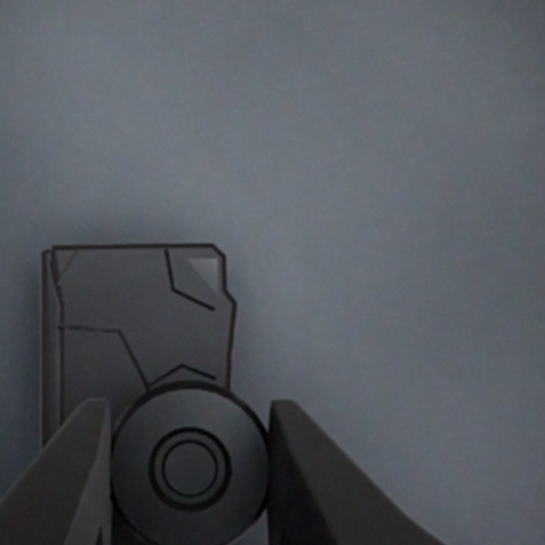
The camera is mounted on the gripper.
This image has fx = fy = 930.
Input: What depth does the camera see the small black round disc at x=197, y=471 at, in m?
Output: 0.111 meters
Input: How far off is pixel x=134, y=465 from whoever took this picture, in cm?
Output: 11.0 centimeters
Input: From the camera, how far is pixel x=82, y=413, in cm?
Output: 10.1 centimeters
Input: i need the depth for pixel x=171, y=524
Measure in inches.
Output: 4.3 inches
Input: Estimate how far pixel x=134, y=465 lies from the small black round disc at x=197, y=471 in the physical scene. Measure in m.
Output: 0.008 meters
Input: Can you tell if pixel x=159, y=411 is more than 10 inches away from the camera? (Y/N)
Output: N
